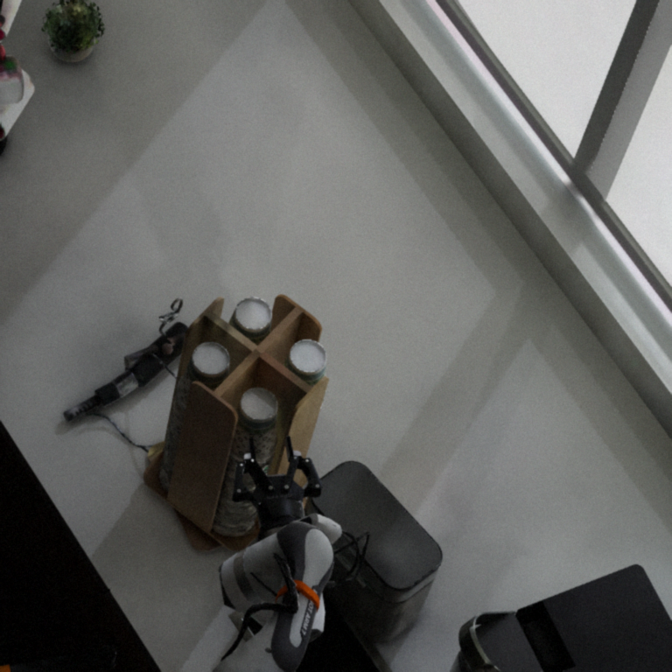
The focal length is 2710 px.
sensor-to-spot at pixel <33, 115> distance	5.0 m
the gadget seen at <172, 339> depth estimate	4.8 m
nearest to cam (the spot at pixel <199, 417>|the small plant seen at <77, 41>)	The spot at pixel <199, 417>
